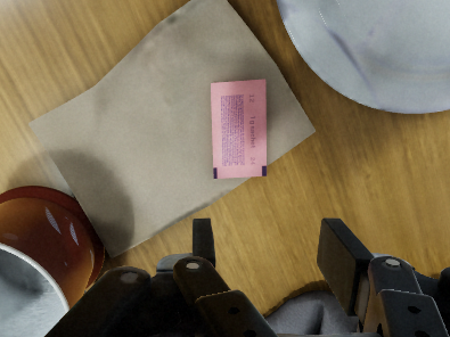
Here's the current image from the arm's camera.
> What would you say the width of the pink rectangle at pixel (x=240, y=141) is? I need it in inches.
Approximately 1.3 inches.
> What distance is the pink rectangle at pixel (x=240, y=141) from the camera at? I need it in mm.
263 millimeters from the camera.
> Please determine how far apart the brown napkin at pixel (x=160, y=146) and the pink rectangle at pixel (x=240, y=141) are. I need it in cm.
It comes to 5.2 centimeters.
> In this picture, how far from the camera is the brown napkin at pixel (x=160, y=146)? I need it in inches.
Estimated at 10.6 inches.
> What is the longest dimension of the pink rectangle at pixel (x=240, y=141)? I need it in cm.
Probably 6.0 centimeters.
